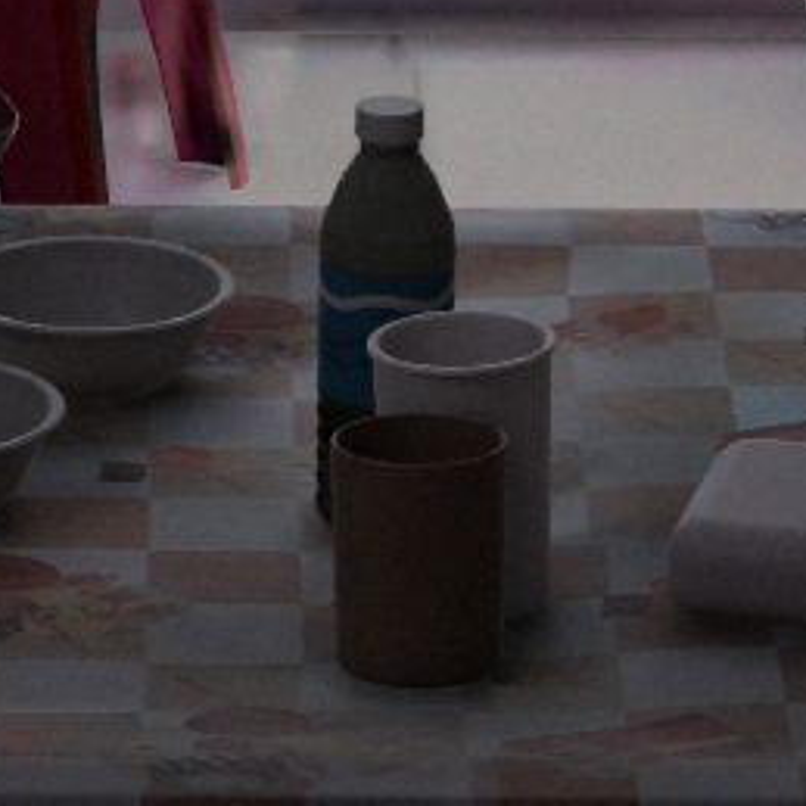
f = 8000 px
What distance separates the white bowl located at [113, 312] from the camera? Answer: approximately 3.79 metres
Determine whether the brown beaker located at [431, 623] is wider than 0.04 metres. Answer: yes
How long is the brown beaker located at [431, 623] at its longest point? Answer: approximately 0.12 metres
